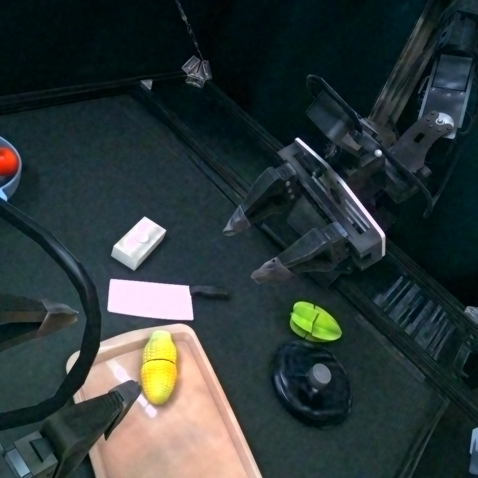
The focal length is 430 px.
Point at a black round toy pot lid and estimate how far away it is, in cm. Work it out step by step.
Location: (315, 392)
Endpoints: (284, 343), (338, 424)
Size in pixels = sqrt((338 - 284)^2 + (424 - 343)^2) = 97 px
True size ≈ 11.5 cm
Depth = focal length * true size / size in pixels = 430 * 11.5 / 97 = 51.0 cm
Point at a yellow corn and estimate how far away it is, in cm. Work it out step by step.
Location: (158, 344)
Endpoints: (144, 347), (175, 346)
Size in pixels = sqrt((175 - 144)^2 + (347 - 346)^2) = 31 px
True size ≈ 3.3 cm
Depth = focal length * true size / size in pixels = 430 * 3.3 / 31 = 45.8 cm
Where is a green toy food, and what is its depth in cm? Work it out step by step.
Location: (303, 320)
Endpoints: (296, 334), (307, 302)
Size in pixels = sqrt((307 - 296)^2 + (334 - 302)^2) = 34 px
True size ≈ 4.6 cm
Depth = focal length * true size / size in pixels = 430 * 4.6 / 34 = 58.2 cm
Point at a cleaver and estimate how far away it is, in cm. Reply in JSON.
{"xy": [176, 296], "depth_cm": 55.0}
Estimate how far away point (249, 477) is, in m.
0.442
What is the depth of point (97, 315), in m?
0.126
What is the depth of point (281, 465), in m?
0.468
